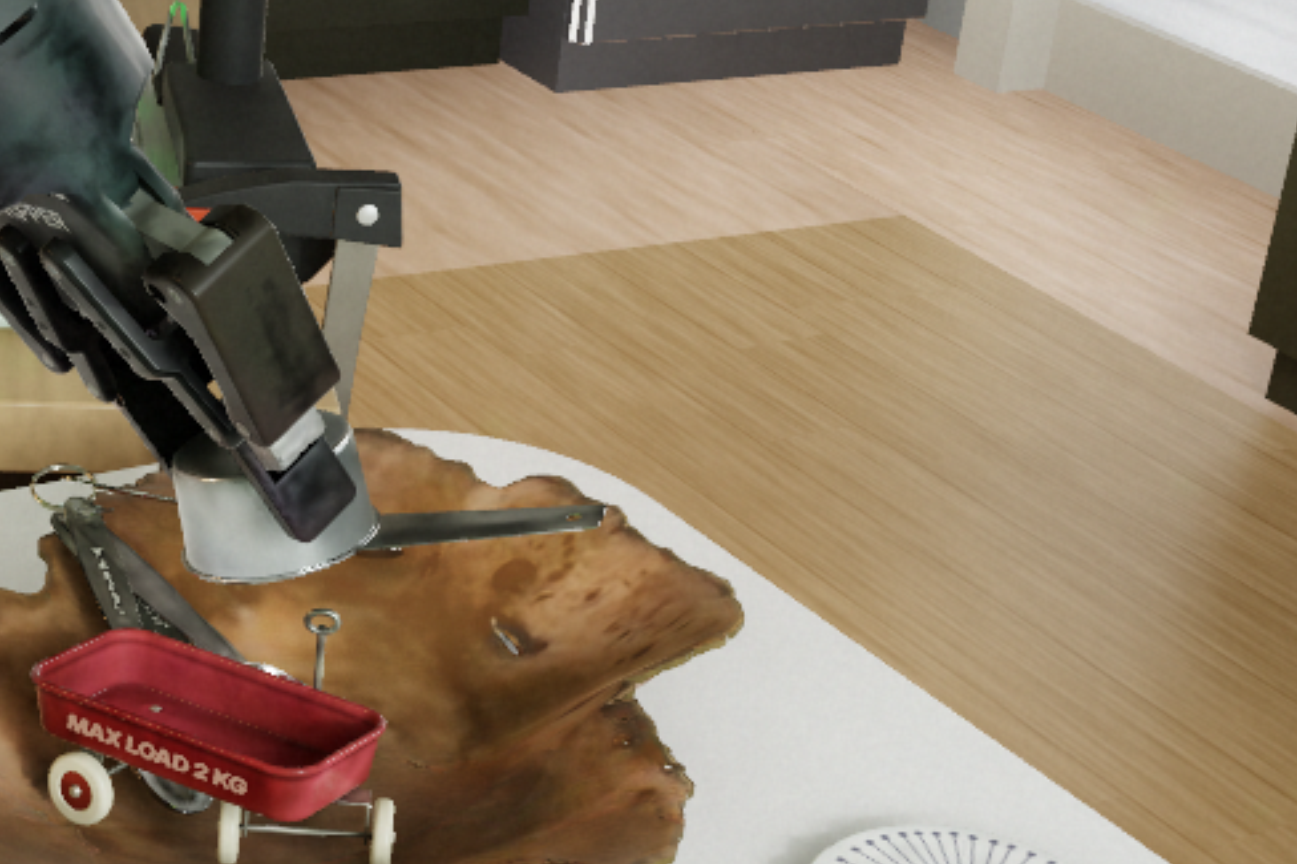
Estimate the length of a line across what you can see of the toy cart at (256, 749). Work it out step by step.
True span ≈ 9.8 cm
Edges: (50, 770), (379, 738)
Span in the image = √((379 - 50)² + (770 - 738)²) = 331 px
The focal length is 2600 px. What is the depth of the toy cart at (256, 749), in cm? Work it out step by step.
Depth = focal length × true span / span in the image = 2600 × 9.8 / 331 = 77.0 cm
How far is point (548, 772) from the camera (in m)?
0.78
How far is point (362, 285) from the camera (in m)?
1.14
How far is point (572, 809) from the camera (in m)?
0.75
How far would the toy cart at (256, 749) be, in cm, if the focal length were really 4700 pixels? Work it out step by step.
Depth = focal length × true span / span in the image = 4700 × 9.8 / 331 = 139.2 cm
